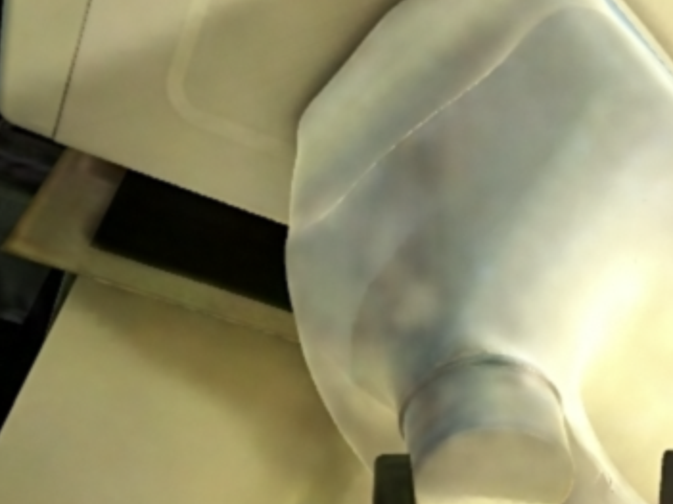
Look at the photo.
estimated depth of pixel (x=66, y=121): 41.1 cm
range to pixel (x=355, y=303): 23.6 cm
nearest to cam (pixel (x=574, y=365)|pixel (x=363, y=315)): Pixel (x=574, y=365)
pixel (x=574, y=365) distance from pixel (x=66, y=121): 29.7 cm
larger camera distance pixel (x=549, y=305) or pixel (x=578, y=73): Pixel (x=578, y=73)
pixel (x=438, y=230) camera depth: 21.2 cm
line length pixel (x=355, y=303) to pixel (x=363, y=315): 1.0 cm
